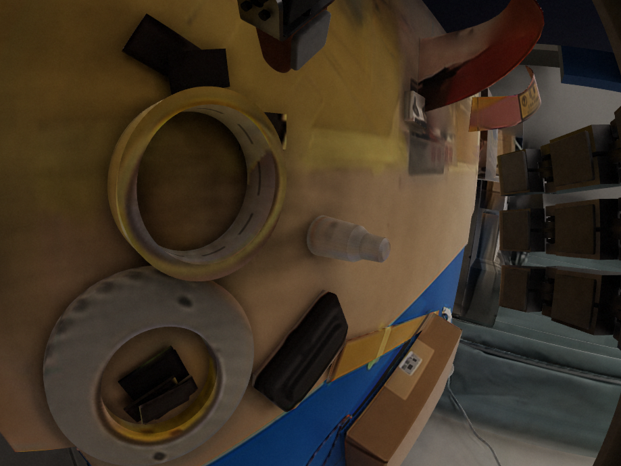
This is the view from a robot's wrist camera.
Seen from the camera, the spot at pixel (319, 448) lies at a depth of 34.4 cm.
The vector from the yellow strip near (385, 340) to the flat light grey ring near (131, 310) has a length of 36.3 cm.
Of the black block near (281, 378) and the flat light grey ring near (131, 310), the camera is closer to the flat light grey ring.
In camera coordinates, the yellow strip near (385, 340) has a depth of 40.3 cm.
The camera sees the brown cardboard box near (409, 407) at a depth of 43.5 cm.
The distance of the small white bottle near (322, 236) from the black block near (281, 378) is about 11.3 cm.
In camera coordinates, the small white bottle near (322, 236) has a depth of 21.6 cm.
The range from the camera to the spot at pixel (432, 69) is 32.9 cm.
